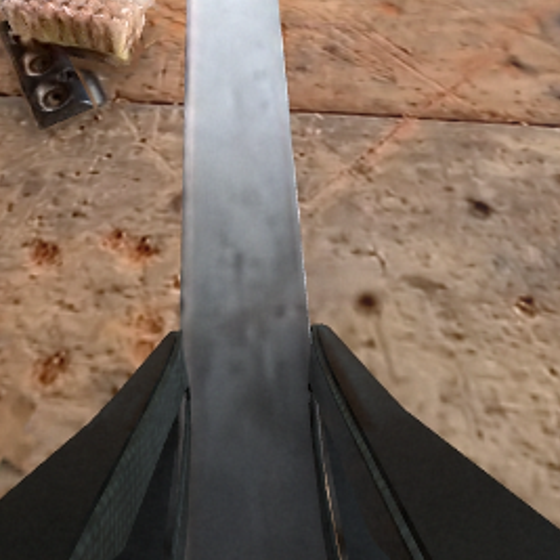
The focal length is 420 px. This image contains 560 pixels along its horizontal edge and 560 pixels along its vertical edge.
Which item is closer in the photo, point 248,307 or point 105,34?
point 248,307

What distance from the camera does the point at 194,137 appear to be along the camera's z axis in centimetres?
10.7

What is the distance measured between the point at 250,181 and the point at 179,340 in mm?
43

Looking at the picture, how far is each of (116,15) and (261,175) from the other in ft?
0.595

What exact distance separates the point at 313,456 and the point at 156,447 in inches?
1.42

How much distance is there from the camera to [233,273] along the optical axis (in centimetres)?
10.1

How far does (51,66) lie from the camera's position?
0.697 ft

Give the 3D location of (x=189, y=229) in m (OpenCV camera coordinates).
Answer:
(-0.023, -0.014, 0.103)

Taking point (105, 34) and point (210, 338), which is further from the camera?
point (105, 34)

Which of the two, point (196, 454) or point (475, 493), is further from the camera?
point (196, 454)

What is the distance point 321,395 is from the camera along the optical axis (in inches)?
3.27

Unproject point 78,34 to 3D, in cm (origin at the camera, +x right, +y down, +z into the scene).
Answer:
(-11.6, -14.0, 20.4)

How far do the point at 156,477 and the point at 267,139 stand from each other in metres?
0.080

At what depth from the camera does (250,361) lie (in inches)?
3.83

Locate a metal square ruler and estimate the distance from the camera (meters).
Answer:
(242, 227), 0.103 meters

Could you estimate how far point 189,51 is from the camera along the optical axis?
113mm

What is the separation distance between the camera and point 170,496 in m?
0.087

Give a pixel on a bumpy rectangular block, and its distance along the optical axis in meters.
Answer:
(40, 11), 0.192 meters

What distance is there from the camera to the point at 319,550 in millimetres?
92
